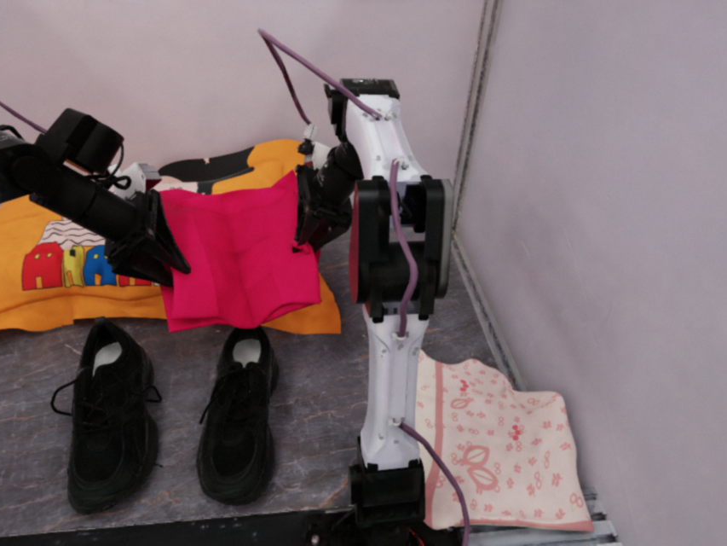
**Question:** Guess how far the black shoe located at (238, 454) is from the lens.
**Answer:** 70 centimeters.

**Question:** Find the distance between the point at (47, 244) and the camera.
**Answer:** 94 centimeters.

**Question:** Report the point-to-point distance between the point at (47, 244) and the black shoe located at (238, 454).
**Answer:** 54 centimeters.

